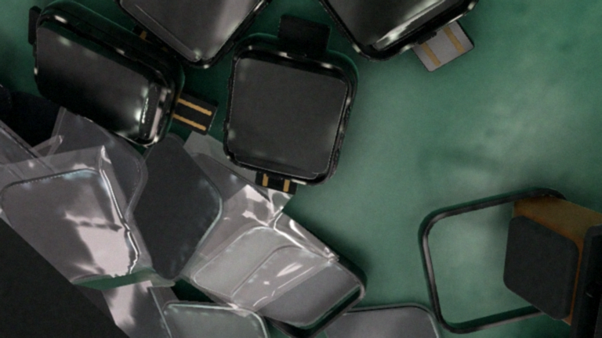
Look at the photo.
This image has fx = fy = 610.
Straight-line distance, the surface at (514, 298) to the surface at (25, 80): 17 cm.
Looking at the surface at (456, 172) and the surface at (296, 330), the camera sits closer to the surface at (456, 172).
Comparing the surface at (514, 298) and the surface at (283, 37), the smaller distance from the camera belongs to the surface at (283, 37).
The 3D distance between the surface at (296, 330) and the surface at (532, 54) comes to 13 cm.
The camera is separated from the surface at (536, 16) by 15 cm.
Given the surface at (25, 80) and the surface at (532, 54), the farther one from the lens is the surface at (25, 80).
